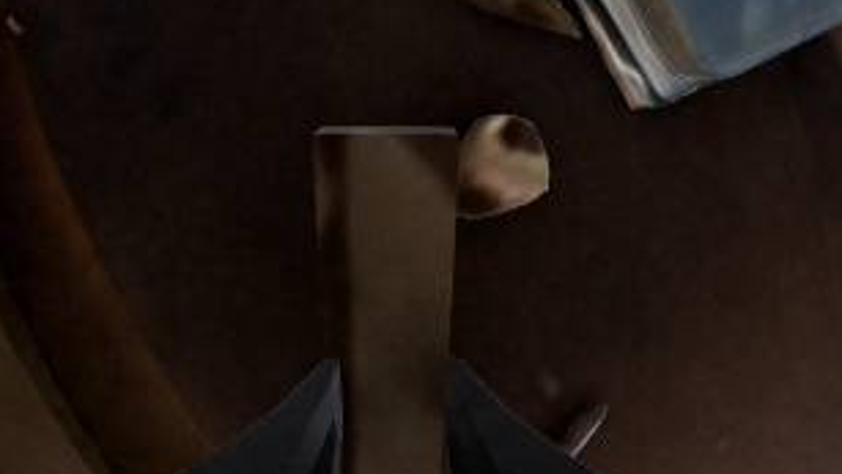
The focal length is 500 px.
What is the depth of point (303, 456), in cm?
7.2
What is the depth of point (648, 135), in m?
0.142
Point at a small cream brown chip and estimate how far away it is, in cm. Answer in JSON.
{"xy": [503, 157], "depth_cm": 12.4}
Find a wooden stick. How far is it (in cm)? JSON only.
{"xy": [371, 204], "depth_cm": 9.6}
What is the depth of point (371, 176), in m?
0.094
